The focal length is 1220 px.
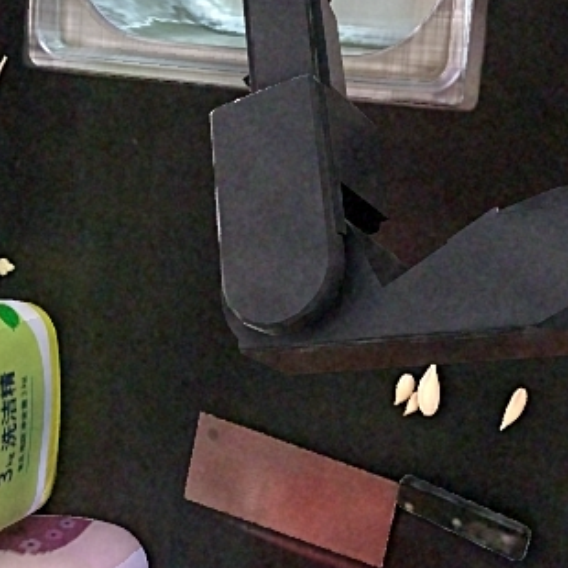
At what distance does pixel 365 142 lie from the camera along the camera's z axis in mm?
829

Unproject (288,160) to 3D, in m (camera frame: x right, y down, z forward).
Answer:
(0.003, -0.079, 0.773)

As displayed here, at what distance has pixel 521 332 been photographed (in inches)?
27.21

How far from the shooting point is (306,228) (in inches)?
29.57

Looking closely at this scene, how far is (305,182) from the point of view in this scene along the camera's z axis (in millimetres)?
762

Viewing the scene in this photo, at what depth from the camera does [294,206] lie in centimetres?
76.1

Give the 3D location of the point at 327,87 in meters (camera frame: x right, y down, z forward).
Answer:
(0.028, -0.129, 0.793)

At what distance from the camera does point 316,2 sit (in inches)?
33.50

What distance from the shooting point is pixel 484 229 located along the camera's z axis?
712 millimetres

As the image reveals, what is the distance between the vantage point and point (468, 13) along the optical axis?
945mm

